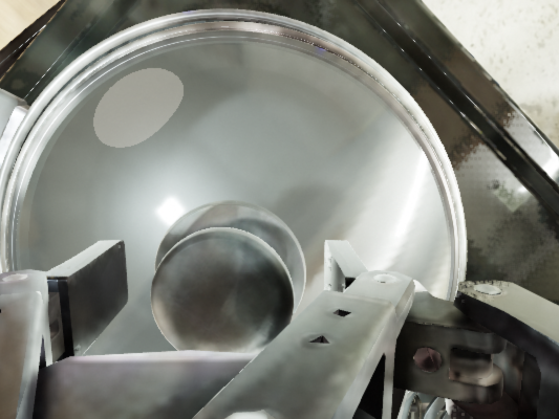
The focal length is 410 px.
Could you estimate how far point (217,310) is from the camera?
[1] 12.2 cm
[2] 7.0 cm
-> [1]
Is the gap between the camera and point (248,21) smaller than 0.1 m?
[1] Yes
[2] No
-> [2]
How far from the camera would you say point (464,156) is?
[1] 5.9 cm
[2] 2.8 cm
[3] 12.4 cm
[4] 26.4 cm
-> [4]
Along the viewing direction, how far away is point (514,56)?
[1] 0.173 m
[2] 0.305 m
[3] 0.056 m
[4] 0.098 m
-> [2]
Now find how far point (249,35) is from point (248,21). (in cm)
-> 0.8 cm.
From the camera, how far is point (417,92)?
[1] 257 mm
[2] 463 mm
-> [1]
